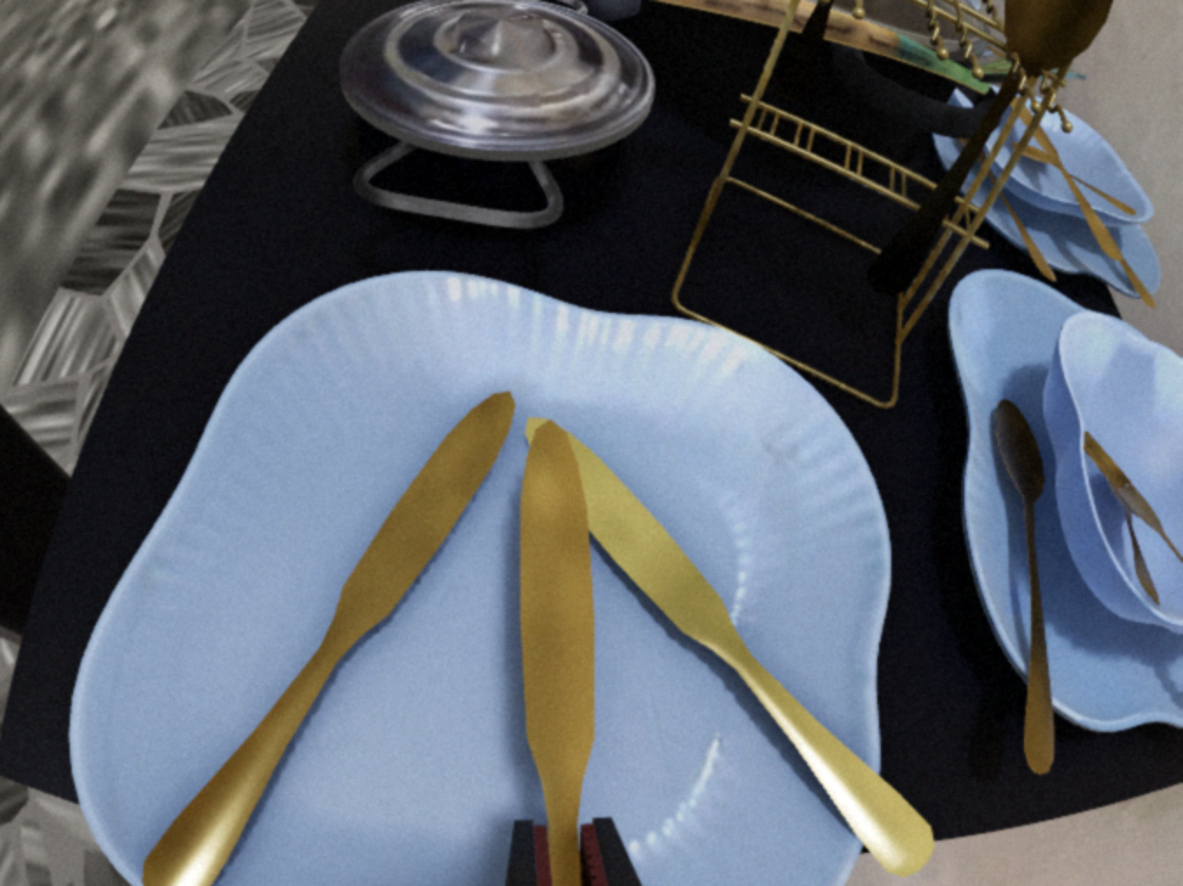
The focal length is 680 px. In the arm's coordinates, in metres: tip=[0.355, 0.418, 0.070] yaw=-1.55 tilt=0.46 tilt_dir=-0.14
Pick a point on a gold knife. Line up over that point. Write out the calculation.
Gold knife: pixel (881, 802)
Spot straight below the gripper: (538, 844)
Gap right in the image ~ 0.106 m
Gap up in the image ~ 0.002 m
Image right, in the arm's axes = (cos(yaw), sin(yaw)) = (cos(-1.55), sin(-1.55)) = (0.021, -1.000)
Image up, in the arm's axes = (-sin(yaw), cos(yaw)) = (1.000, 0.021)
Move = gap right * image right + gap up * image up = 0.106 * (0.021, -1.000) + 0.002 * (1.000, 0.021) = (0.004, -0.106) m
Goal = tip + move = (0.355, 0.418) + (0.004, -0.106) = (0.359, 0.312) m
Length of the move = sqrt(0.004**2 + (-0.106)**2) = 0.106 m
Lined up before moving (within 0.02 m)? 0.106 >= 0.02, so no
